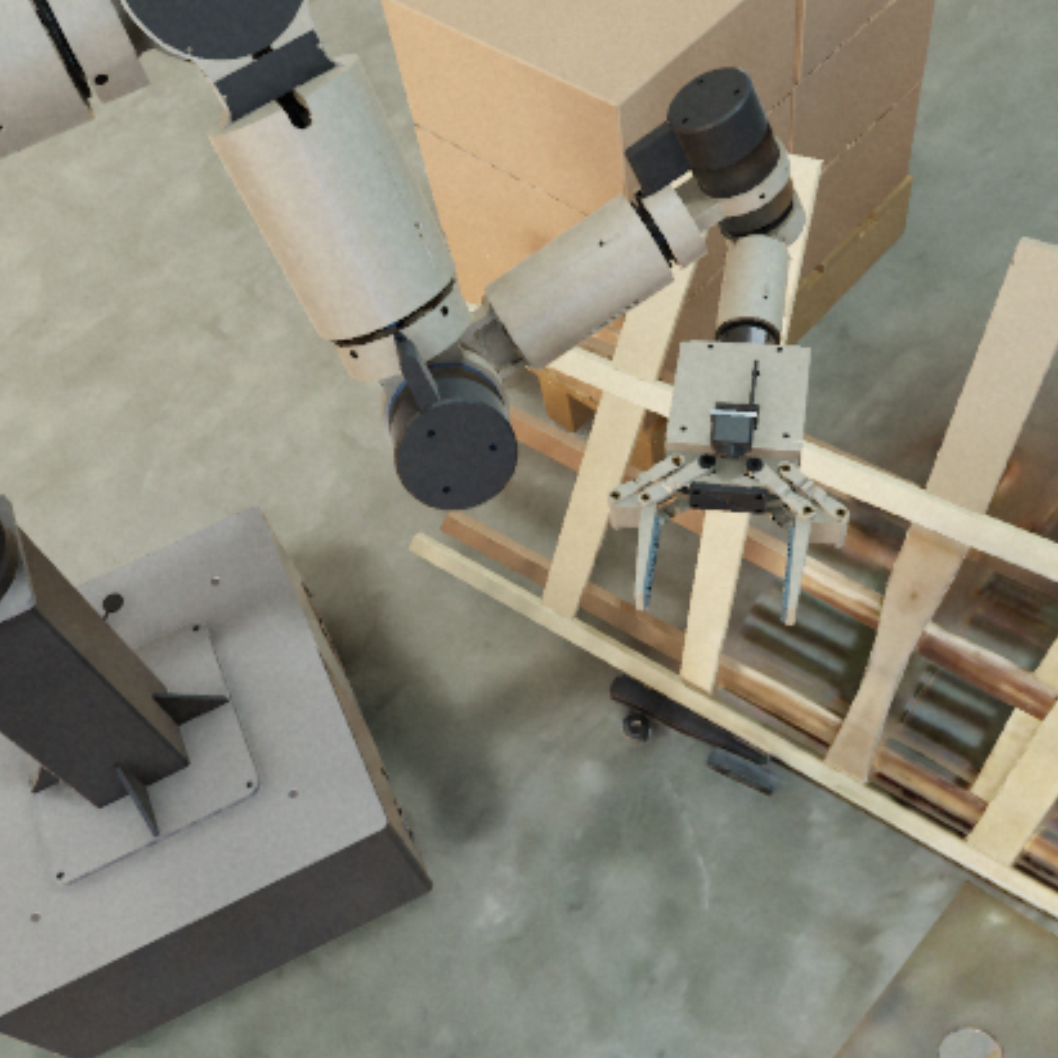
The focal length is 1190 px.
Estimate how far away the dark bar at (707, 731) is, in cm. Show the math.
Actual size ≈ 23.2 cm
Opposite edges: (612, 684), (766, 761)
Apparent size = √((766 − 612)² + (761 − 684)²) = 172 px
Depth = focal length × actual size ÷ apparent size = 1190 × 23.2 ÷ 172 = 160.5 cm
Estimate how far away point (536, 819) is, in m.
1.612
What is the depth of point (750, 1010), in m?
1.448
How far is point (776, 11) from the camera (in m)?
1.395
